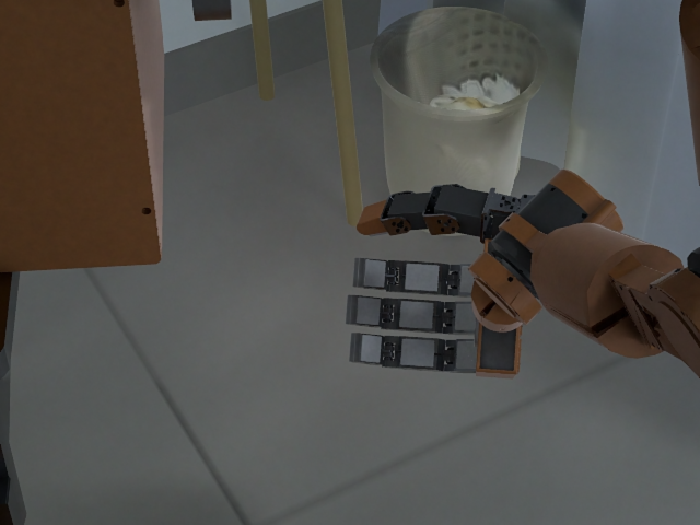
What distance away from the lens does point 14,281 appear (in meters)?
0.690

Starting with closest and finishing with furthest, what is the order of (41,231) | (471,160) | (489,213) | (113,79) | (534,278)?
(113,79) → (41,231) → (534,278) → (489,213) → (471,160)

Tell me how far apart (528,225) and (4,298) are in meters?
0.519

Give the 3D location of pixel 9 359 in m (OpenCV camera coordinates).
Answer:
(-0.152, 0.043, 0.664)

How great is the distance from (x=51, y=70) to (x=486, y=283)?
1.834 feet

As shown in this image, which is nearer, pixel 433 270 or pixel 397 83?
pixel 433 270

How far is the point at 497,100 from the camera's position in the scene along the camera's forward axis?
2.234 m

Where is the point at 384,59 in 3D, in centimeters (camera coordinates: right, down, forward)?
(5.0, -29.2, 213.9)

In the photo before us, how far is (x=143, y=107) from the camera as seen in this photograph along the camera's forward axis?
2.067 feet

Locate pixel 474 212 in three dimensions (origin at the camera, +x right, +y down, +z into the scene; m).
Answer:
(0.110, -0.044, 1.323)

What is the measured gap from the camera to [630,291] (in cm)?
89.5

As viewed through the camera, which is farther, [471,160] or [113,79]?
[471,160]

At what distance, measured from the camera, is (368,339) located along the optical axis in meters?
1.461

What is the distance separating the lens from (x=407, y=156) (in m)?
2.131

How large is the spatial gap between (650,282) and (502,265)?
0.231 metres

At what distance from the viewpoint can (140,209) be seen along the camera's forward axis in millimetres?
663

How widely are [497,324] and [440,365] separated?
305mm

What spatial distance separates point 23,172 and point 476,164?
4.936 ft

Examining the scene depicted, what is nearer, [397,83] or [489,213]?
[489,213]

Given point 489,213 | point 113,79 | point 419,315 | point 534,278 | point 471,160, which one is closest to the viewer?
point 113,79

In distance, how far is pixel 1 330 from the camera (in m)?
0.659

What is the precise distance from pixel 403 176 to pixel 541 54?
26.6 cm

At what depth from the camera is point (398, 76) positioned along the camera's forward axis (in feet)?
7.182
